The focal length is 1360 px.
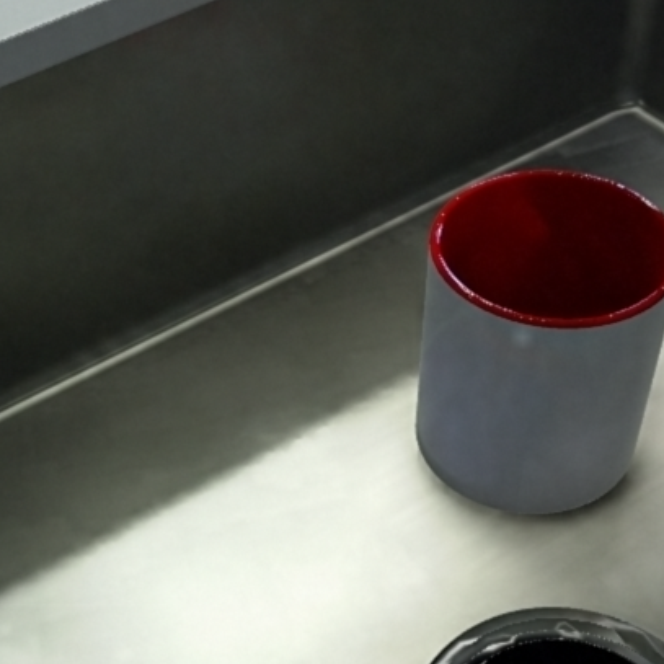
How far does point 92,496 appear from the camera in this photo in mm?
567

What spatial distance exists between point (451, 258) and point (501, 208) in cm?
2.8

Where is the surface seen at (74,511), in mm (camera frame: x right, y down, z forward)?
(-108, 75, 562)

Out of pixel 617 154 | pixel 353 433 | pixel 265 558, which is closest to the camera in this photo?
pixel 265 558

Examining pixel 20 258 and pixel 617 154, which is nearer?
pixel 20 258

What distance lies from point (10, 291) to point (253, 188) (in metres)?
0.126

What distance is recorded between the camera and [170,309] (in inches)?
25.33

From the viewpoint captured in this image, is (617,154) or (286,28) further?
(617,154)

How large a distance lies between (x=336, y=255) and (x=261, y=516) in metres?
0.168

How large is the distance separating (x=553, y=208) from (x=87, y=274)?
20.3 centimetres

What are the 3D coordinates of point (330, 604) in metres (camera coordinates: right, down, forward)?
(0.000, 0.106, 0.525)

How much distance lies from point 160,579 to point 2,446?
0.350 feet

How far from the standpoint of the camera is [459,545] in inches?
21.45

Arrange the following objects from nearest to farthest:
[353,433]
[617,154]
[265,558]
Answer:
[265,558] → [353,433] → [617,154]

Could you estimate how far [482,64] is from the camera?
682 mm

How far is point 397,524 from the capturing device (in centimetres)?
55.3

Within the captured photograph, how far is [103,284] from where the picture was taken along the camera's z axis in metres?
0.609

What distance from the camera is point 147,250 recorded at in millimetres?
614

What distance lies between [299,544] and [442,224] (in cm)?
14.0

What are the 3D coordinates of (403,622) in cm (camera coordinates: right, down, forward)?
(2.8, 11.1, 51.8)

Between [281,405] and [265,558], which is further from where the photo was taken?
[281,405]

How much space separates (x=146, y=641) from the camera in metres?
0.513

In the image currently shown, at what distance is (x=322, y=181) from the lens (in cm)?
65.9
